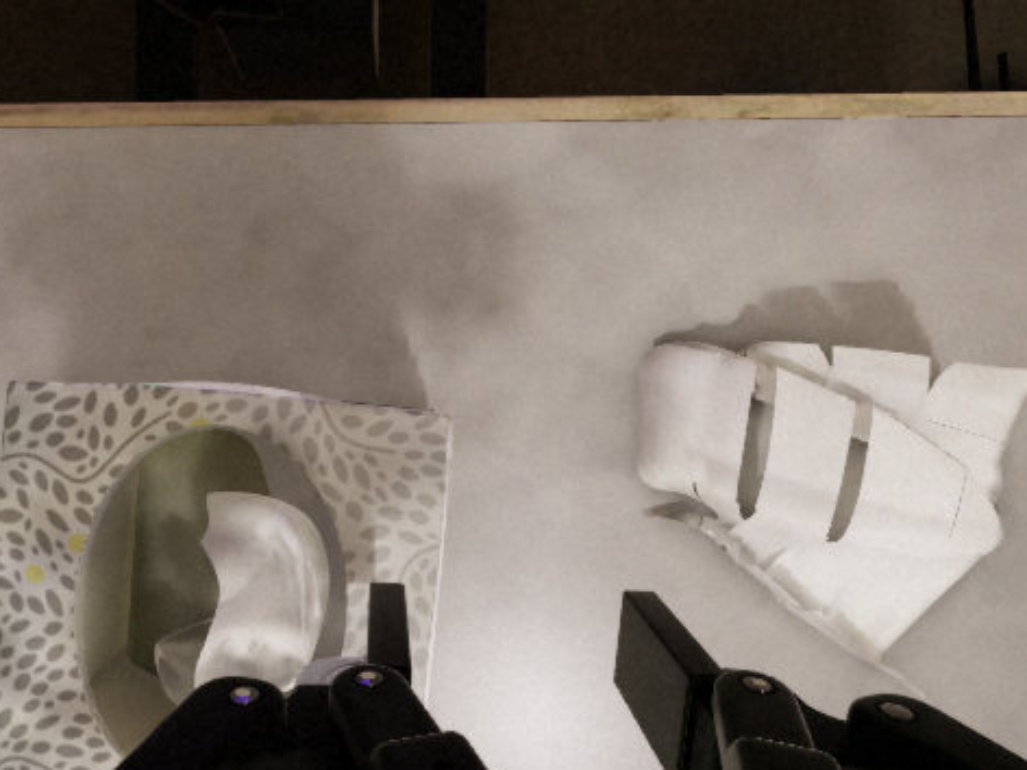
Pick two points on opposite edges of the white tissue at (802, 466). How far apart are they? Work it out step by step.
Real size: about 15.0 cm
Endpoints: (637, 404), (1000, 540)
Size in the image = sqrt((1000 - 637)^2 + (540 - 404)^2) = 388 px
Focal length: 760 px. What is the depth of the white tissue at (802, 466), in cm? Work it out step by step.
Distance from the camera = focal length * real size / size in the image = 760 * 15.0 / 388 = 29.4 cm
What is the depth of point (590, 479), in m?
0.32
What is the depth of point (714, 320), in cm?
31.9
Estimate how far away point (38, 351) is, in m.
0.32
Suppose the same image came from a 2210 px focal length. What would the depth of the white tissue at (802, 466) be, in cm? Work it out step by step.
Distance from the camera = focal length * real size / size in the image = 2210 * 15.0 / 388 = 85.4 cm
